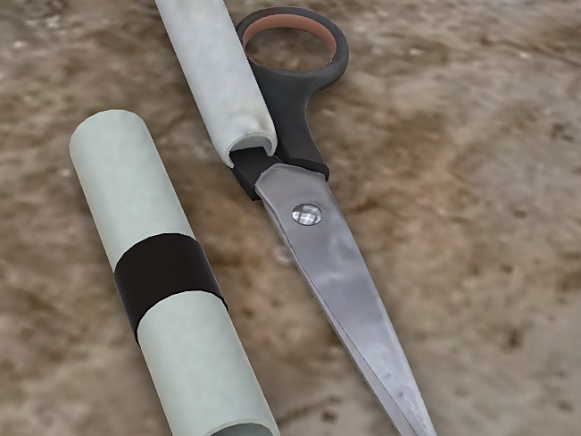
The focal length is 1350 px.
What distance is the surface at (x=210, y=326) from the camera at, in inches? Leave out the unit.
9.8
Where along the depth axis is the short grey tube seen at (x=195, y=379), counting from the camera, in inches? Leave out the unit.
9.4
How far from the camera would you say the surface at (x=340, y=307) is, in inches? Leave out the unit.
10.8
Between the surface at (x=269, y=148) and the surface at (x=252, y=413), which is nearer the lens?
surface at (x=252, y=413)
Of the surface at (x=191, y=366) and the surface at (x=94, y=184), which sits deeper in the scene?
surface at (x=94, y=184)
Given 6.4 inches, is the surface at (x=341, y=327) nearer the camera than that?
No
